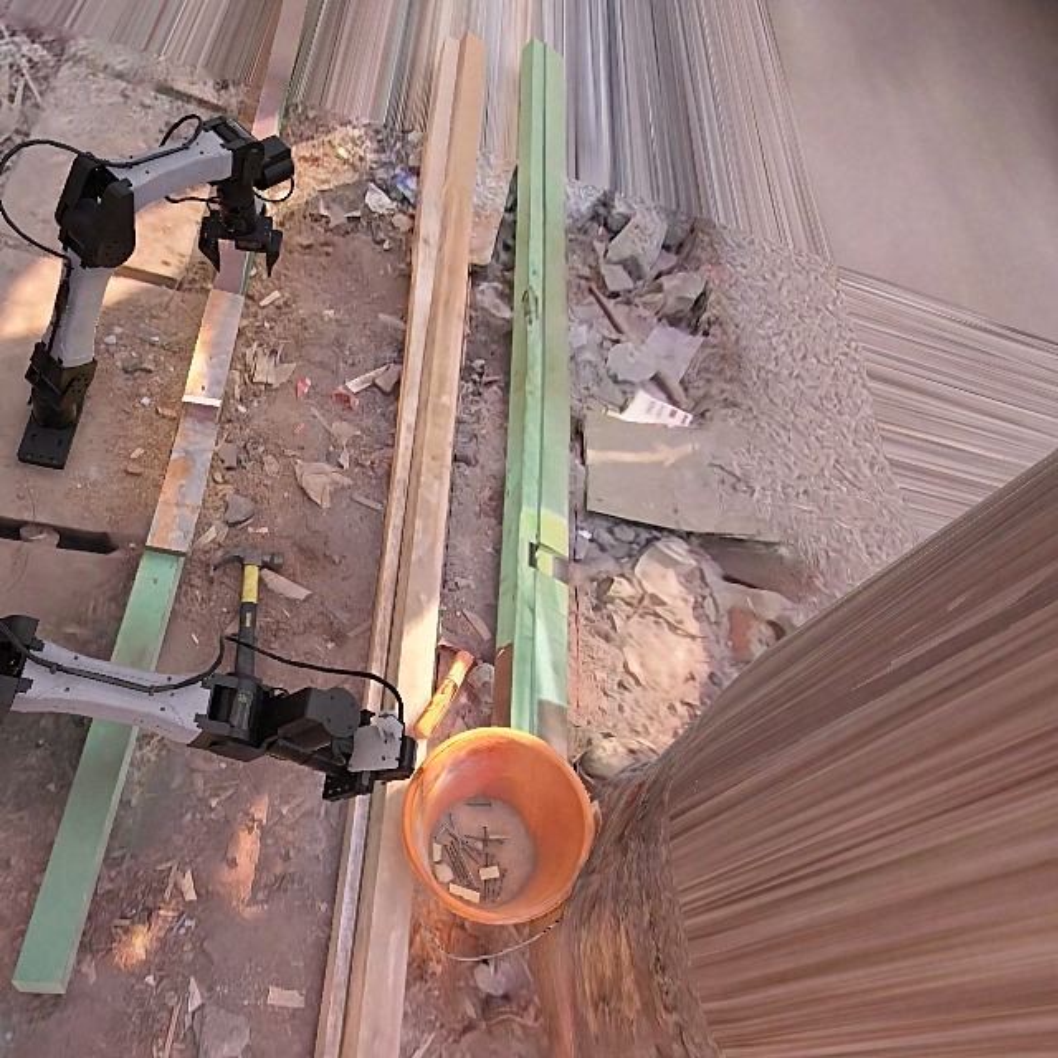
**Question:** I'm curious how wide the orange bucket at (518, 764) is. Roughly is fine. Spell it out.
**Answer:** Twenty-five centimetres

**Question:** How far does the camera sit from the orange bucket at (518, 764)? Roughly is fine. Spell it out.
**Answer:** One hundred thirty centimetres

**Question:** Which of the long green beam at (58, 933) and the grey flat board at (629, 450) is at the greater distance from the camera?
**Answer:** The grey flat board

